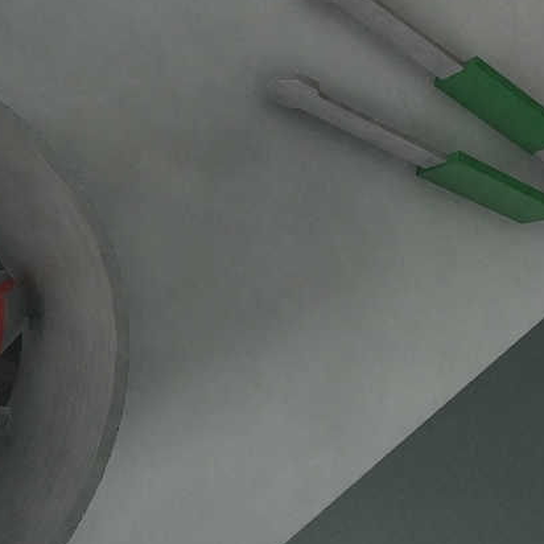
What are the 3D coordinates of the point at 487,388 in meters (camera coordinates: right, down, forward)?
(0.465, 0.249, 1.306)

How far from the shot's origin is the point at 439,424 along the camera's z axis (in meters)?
1.225

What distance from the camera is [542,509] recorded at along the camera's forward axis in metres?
1.349

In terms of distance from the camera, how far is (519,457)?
133.2 centimetres

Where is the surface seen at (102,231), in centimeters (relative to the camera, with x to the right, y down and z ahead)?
(-3.4, -0.8, 10.7)

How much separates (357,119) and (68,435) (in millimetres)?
146

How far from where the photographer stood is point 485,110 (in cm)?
25.3

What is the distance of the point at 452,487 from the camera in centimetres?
122.5

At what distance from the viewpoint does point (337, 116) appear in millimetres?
205

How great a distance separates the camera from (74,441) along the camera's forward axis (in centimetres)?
11.1

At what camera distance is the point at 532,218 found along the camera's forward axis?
0.257 m

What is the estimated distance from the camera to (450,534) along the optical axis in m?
1.211

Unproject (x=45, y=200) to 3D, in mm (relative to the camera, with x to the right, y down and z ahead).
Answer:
(-48, -15, 112)
